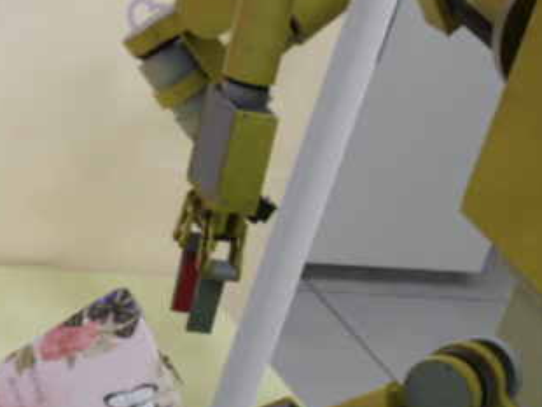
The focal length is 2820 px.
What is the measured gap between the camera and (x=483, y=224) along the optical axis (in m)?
2.678

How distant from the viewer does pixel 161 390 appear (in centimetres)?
235.3

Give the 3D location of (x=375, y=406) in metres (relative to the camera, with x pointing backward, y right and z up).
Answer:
(-2.271, 0.084, -0.163)

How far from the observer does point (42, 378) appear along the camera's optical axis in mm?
2451

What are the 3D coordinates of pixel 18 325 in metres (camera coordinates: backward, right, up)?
(-2.831, -0.254, -0.123)

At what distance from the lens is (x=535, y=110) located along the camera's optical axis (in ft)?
8.592

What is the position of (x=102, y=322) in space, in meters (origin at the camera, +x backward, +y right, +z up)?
(-2.472, -0.148, -0.104)

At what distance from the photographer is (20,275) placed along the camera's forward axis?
293.5 centimetres

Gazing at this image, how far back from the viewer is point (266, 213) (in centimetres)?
254.2

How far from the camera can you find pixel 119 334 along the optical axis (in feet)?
8.020

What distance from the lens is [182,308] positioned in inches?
101.70

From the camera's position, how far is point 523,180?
262.8 cm
